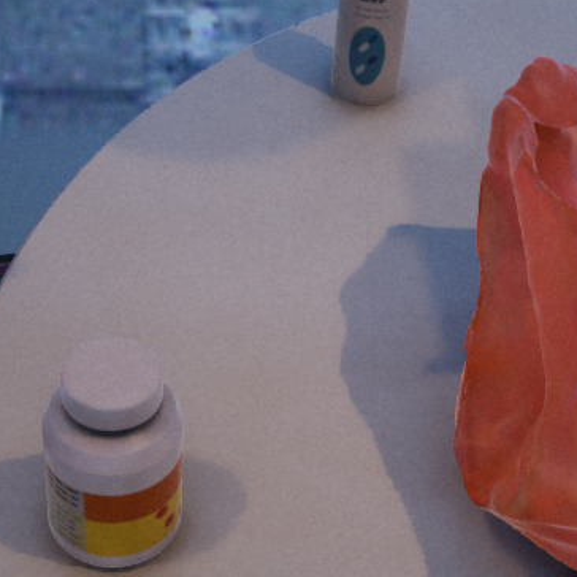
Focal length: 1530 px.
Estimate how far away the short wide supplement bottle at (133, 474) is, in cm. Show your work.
Actual span ≈ 5.6 cm
Opposite edges: (46, 477), (182, 473)
Span in pixels = √((182 - 46)² + (477 - 473)²) = 136 px
Depth = focal length × actual span / span in pixels = 1530 × 5.6 / 136 = 63.0 cm
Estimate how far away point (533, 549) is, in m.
0.674
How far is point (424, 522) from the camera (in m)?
0.681
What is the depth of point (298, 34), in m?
0.975
